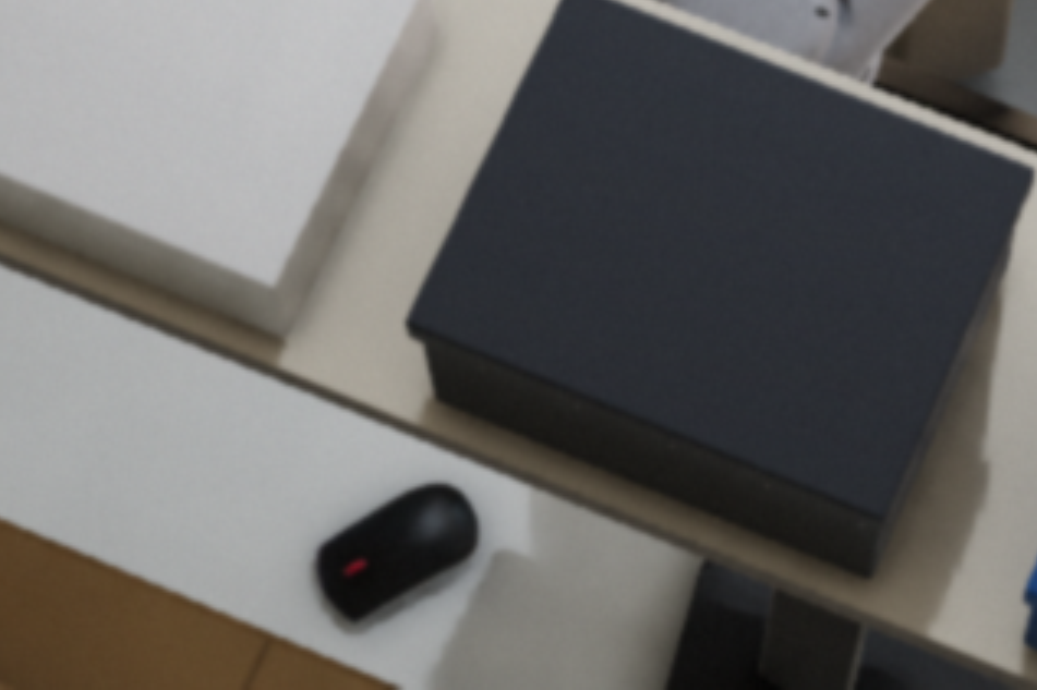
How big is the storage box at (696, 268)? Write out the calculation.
Physical size ≈ 25.2 cm
Endpoints: (474, 176), (958, 377)
Apparent size = √((958 - 474)² + (377 - 176)²) = 524 px
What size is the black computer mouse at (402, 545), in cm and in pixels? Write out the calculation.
Physical size ≈ 11.2 cm
Endpoints: (321, 590), (473, 507)
Apparent size = √((473 - 321)² + (590 - 507)²) = 173 px
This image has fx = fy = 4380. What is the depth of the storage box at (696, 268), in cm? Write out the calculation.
Distance from the camera = focal length · physical size / apparent size = 4380 · 25.2 / 524 = 210.6 cm
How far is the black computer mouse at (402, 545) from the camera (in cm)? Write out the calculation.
Distance from the camera = focal length · physical size / apparent size = 4380 · 11.2 / 173 = 283.6 cm
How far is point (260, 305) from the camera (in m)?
2.178
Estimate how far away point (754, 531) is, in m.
2.183
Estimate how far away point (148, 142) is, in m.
2.150
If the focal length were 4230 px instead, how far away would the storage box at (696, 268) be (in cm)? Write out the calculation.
Distance from the camera = focal length · physical size / apparent size = 4230 · 25.2 / 524 = 203.4 cm
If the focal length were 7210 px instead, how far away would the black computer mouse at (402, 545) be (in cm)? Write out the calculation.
Distance from the camera = focal length · physical size / apparent size = 7210 · 11.2 / 173 = 466.8 cm
